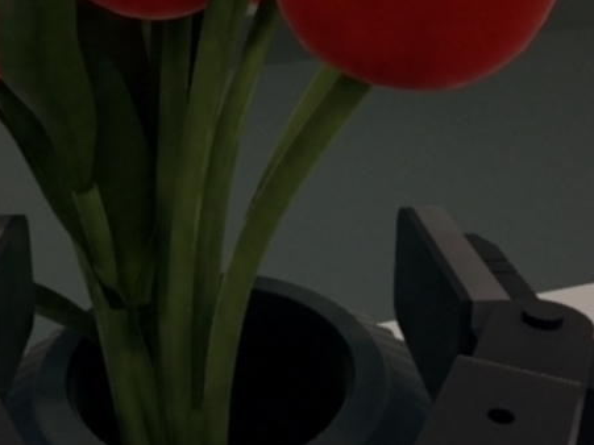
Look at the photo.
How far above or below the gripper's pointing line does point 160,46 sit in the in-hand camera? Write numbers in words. up thirty-seven millimetres
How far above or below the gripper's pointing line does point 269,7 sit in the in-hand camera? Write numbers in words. up forty-three millimetres
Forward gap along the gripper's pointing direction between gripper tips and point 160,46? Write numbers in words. seven millimetres
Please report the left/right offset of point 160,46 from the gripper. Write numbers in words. left nine millimetres
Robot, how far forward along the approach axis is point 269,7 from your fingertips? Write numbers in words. nine millimetres
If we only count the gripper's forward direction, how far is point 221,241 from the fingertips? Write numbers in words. six millimetres
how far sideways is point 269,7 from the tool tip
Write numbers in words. right nine millimetres
